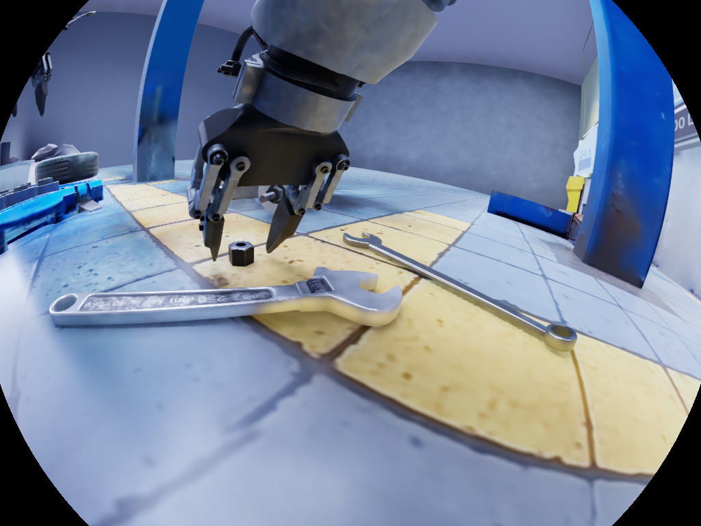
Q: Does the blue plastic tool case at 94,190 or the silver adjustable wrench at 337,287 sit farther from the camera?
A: The blue plastic tool case
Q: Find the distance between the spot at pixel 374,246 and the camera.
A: 11.1 in
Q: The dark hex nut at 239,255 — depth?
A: 7.9 in
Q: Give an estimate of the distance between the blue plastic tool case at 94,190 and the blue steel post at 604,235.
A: 46.0 in
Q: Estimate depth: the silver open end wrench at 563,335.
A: 5.8 in
